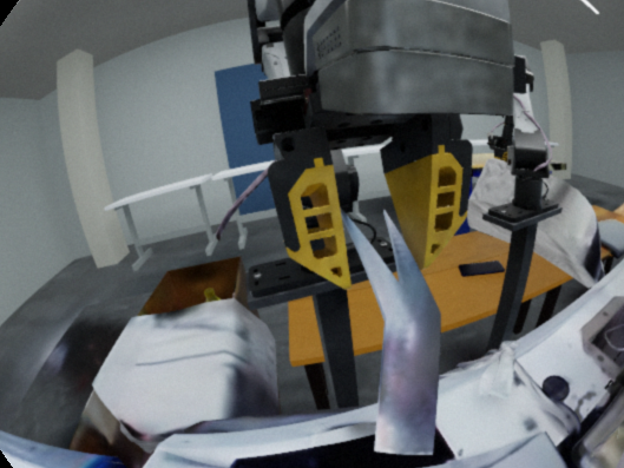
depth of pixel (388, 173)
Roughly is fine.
16 cm
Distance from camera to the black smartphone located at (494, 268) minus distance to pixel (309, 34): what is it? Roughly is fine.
71 cm
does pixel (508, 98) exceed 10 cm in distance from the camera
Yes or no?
no
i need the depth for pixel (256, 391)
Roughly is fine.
47 cm
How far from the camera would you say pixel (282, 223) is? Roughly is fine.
11 cm
